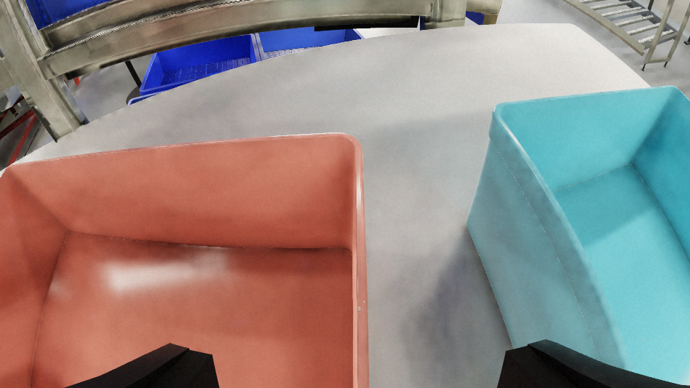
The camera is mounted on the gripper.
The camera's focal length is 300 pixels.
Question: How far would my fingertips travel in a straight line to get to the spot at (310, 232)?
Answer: 125 millimeters

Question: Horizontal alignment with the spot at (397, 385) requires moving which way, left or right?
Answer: right

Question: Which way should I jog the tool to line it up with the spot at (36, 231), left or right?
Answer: left

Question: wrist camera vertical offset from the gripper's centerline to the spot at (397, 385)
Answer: down by 70 millimeters

